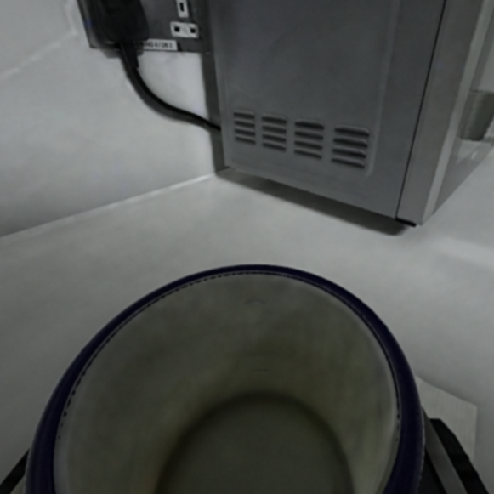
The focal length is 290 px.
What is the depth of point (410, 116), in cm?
24.5
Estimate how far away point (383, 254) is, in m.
0.27
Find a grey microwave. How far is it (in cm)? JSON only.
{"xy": [354, 25], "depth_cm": 24.4}
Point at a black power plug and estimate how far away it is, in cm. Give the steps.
Position in the image: (110, 20)
Edges: (96, 30), (145, 14)
Size in pixels = sqrt((145 - 96)**2 + (30 - 14)**2) = 52 px
Real size ~ 5.1 cm
Distance = focal length * real size / size in pixels = 290 * 5.1 / 52 = 28.4 cm
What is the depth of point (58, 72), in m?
0.28
